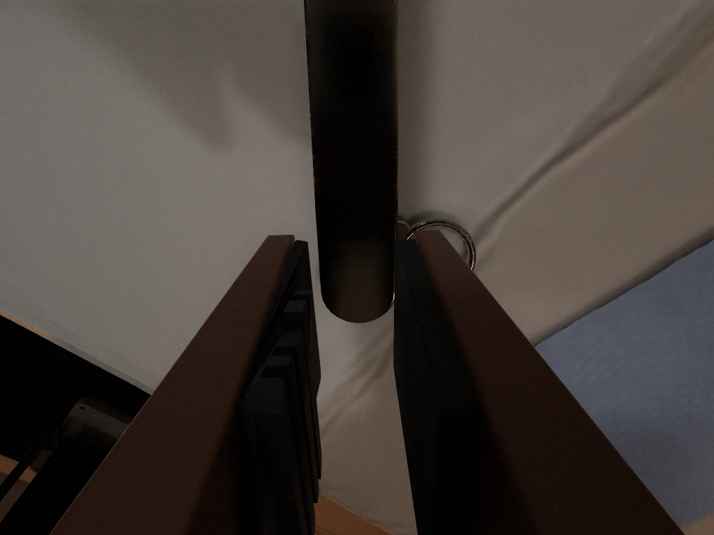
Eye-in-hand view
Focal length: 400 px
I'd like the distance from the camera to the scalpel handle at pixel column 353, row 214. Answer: Approximately 60 mm.
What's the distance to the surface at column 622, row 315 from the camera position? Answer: Approximately 129 mm.
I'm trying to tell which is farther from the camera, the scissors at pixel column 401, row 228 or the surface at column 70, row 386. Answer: The surface at column 70, row 386.
